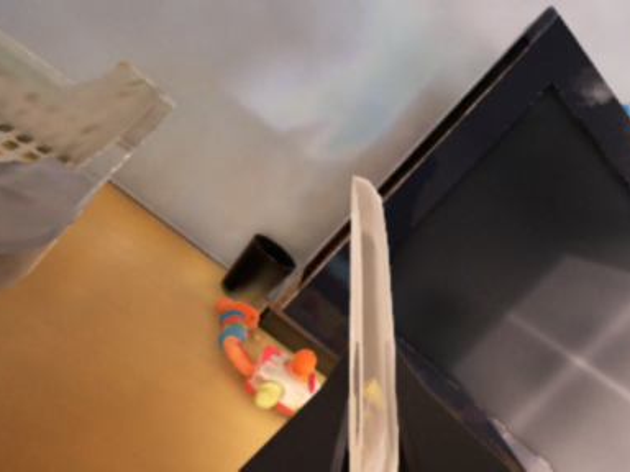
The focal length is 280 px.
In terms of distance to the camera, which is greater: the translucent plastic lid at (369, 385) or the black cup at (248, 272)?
the black cup
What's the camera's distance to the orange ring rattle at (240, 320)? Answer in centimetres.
about 35 cm
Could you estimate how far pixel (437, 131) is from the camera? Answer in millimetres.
about 340 mm
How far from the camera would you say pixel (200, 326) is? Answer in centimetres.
about 34 cm
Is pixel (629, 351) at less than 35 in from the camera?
yes
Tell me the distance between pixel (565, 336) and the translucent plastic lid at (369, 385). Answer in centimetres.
about 53 cm
